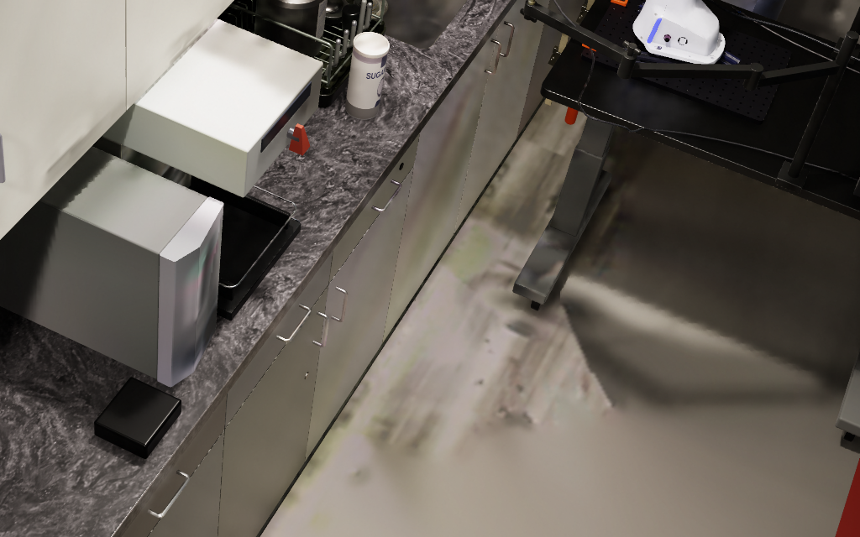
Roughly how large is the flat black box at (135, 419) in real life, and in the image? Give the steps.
Actual span ≈ 12.4 cm
Edges: (116, 445), (158, 389)
Span in the image = √((158 - 116)² + (445 - 389)²) = 70 px
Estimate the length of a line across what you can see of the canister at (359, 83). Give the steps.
Actual span ≈ 7.2 cm
Edges: (348, 82), (382, 87)
Span in the image = √((382 - 348)² + (87 - 82)²) = 34 px
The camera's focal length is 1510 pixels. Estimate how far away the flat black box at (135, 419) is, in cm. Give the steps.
Depth = focal length · actual span / span in the image = 1510 · 12.4 / 70 = 267.5 cm
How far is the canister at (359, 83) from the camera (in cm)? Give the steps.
Depth = focal length · actual span / span in the image = 1510 · 7.2 / 34 = 319.8 cm
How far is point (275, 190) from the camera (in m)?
3.082
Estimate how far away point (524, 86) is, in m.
4.307
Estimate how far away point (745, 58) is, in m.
3.676
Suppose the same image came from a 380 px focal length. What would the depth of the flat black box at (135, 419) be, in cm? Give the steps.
Depth = focal length · actual span / span in the image = 380 · 12.4 / 70 = 67.3 cm
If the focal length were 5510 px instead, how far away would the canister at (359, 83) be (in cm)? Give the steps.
Depth = focal length · actual span / span in the image = 5510 · 7.2 / 34 = 1166.8 cm
